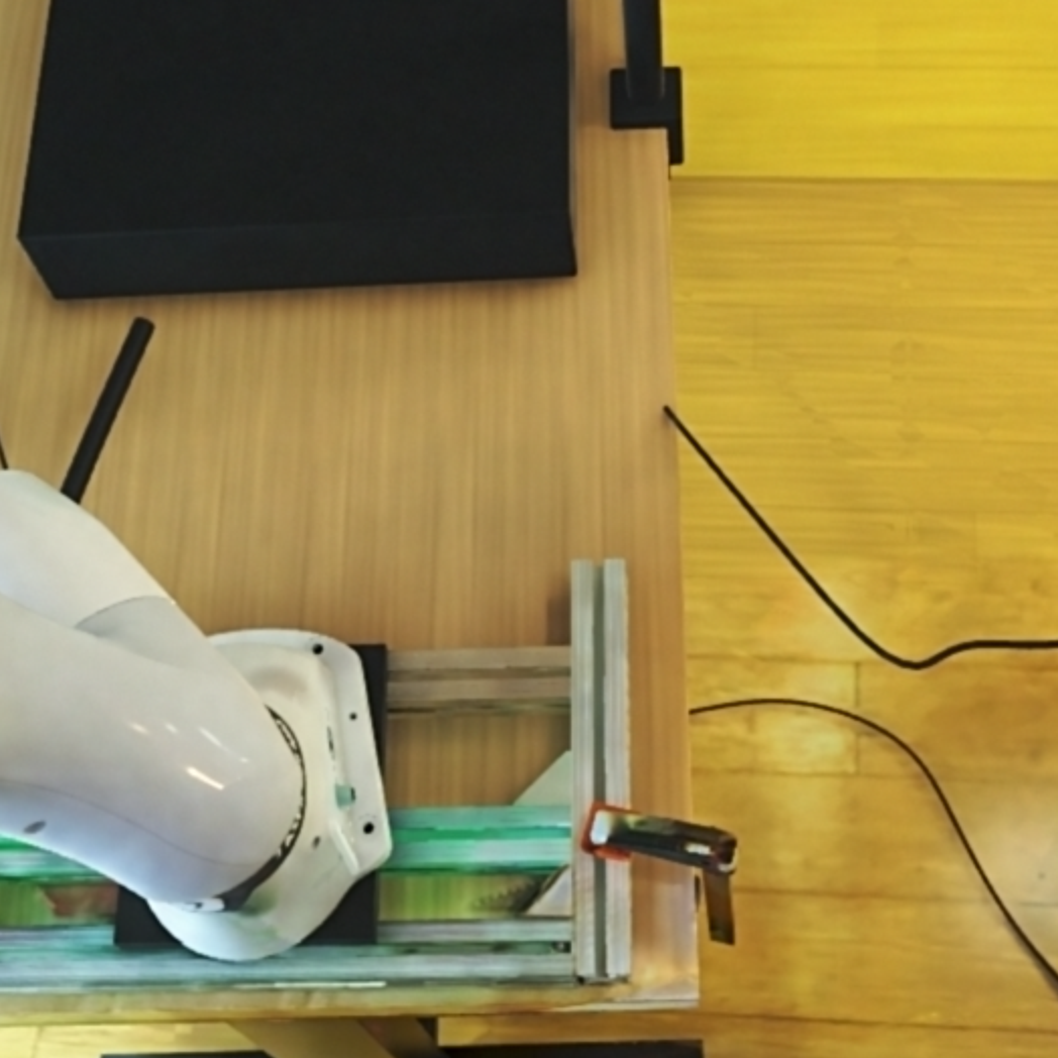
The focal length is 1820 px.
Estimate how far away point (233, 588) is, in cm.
134.3
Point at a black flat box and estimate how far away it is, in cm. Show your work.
Position in the image: (219, 97)
Opposite edges: (44, 43), (575, 19)
Apparent span = √((575 − 44)² + (43 − 19)²) = 532 px
Actual span ≈ 42.3 cm
Depth = focal length × actual span ÷ apparent span = 1820 × 42.3 ÷ 532 = 144.7 cm
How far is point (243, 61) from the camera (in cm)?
143.2
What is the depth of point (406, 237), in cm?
138.0
